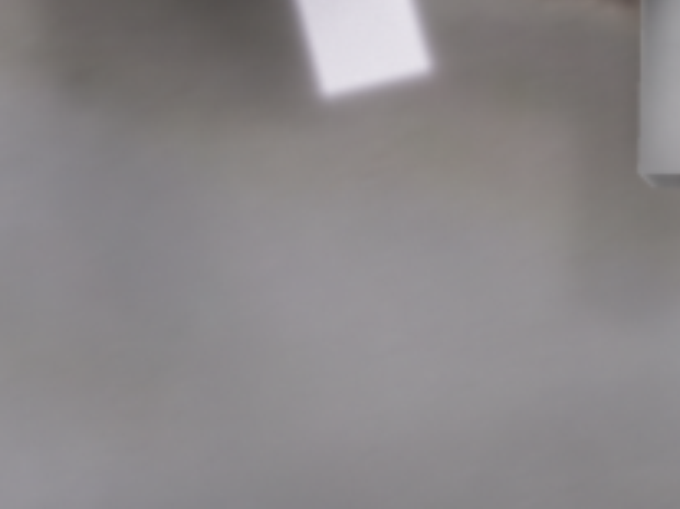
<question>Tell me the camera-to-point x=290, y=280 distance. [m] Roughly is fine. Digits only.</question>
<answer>0.17</answer>
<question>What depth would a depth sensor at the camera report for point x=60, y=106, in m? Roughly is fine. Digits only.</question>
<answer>0.17</answer>
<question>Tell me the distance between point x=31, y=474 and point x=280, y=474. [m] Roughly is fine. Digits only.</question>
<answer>0.02</answer>
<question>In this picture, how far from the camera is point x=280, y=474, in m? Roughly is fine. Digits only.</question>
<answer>0.17</answer>
